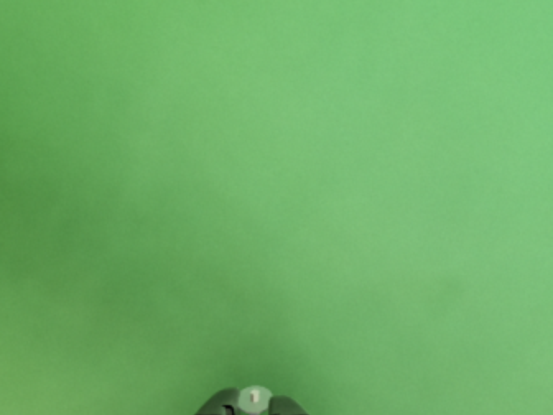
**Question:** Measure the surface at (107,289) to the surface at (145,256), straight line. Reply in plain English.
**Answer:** The distance is about 1.6 centimeters.

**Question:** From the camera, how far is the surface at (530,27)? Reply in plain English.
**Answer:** 8.4 centimeters or so.

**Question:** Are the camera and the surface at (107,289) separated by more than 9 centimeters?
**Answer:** Yep

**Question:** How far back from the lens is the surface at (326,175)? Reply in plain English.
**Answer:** 10.3 centimeters from the camera.

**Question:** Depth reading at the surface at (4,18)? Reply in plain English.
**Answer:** Estimated at 10.2 centimeters.

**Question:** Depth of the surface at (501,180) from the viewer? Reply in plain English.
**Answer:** It's 9.5 centimeters away.

